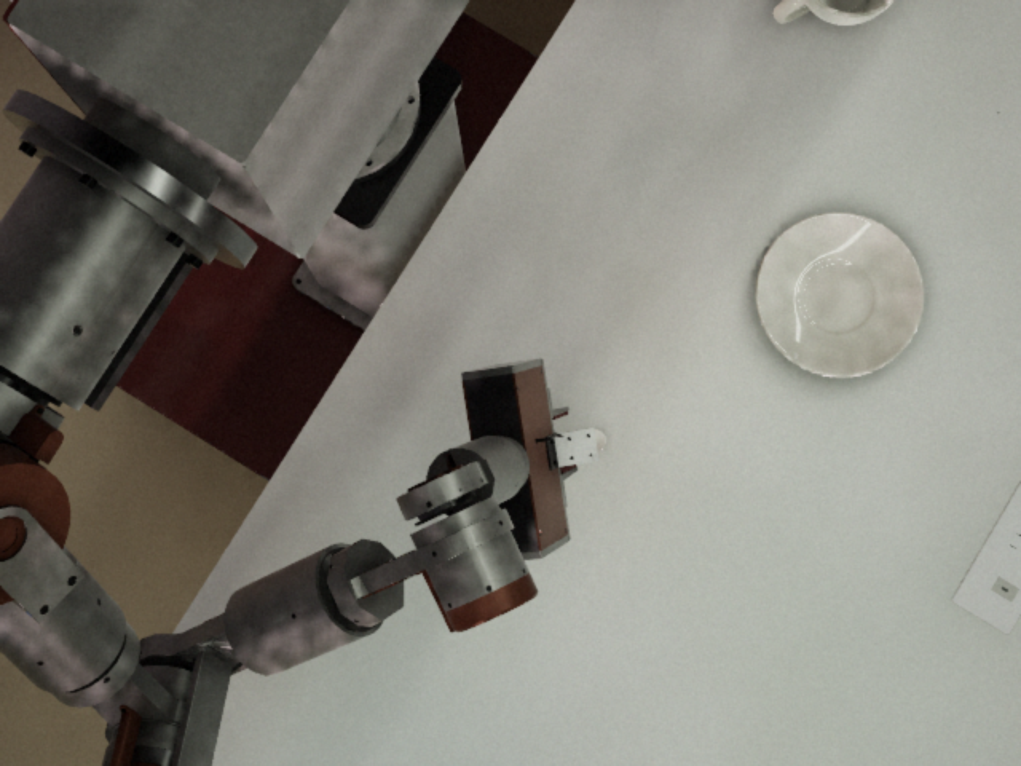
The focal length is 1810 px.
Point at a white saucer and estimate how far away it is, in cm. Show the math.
Location: (855, 300)
Edges: (756, 295), (923, 295)
Size in pixels = 923 - 756 = 167 px
True size ≈ 14.9 cm
Depth = focal length × true size / size in pixels = 1810 × 14.9 / 167 = 161.5 cm
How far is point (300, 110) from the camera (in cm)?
107.4
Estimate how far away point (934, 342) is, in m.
1.623
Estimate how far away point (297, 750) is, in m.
1.583
